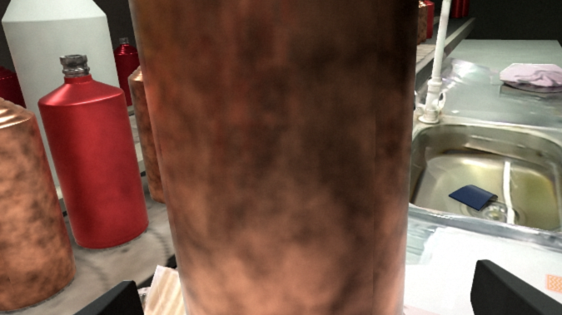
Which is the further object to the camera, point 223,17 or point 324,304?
point 324,304

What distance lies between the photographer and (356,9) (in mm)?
89

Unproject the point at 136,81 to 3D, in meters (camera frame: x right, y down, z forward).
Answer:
(-0.167, -0.090, 0.512)

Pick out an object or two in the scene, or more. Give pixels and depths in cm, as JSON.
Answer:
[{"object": "white tap", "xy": [431, 105], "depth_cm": 89.8}, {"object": "copper bottle", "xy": [23, 243], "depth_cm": 38.3}, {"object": "pale pink rag", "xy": [544, 79], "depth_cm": 112.2}, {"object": "red bottle", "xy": [71, 110], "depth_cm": 42.2}]

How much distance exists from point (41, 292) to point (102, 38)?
324 mm

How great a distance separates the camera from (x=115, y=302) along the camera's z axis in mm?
103

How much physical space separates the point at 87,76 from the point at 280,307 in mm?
401

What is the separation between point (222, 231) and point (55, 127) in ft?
1.251

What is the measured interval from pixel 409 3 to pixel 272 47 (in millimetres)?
38

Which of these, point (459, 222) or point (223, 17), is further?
point (459, 222)

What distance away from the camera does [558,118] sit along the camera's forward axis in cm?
89.0

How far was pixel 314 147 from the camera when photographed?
0.323 ft

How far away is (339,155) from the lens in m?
0.100

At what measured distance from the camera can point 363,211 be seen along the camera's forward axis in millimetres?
110

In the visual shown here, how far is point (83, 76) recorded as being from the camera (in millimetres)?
441

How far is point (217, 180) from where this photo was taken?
105mm

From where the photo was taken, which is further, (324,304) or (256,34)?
(324,304)

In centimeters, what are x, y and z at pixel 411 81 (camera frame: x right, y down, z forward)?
(3.5, -2.1, 11.2)
